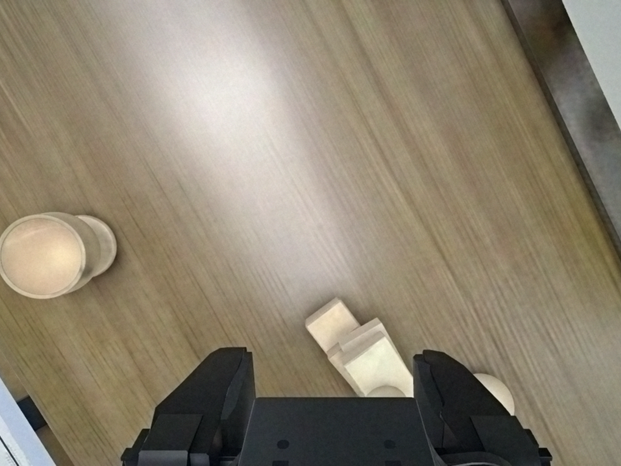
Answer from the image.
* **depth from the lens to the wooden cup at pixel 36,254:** 283 mm
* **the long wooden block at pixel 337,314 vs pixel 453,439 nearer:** Pixel 453,439
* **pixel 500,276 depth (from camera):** 337 mm
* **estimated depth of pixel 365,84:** 321 mm
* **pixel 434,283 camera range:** 334 mm
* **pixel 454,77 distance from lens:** 325 mm
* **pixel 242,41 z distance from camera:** 314 mm
